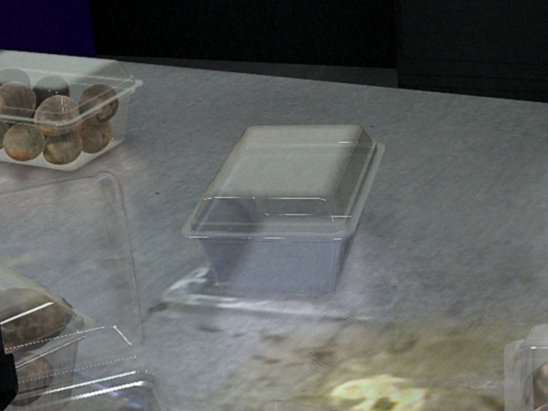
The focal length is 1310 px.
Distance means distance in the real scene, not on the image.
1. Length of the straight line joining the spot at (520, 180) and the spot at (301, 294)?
about 23.7 centimetres
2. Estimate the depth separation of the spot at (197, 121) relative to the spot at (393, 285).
about 33.5 centimetres
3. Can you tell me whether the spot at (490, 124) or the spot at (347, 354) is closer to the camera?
the spot at (347, 354)
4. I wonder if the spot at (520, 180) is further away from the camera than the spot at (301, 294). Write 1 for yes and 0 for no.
1
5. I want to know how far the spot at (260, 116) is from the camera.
about 121.1 centimetres
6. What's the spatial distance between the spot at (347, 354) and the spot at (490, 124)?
about 39.9 centimetres
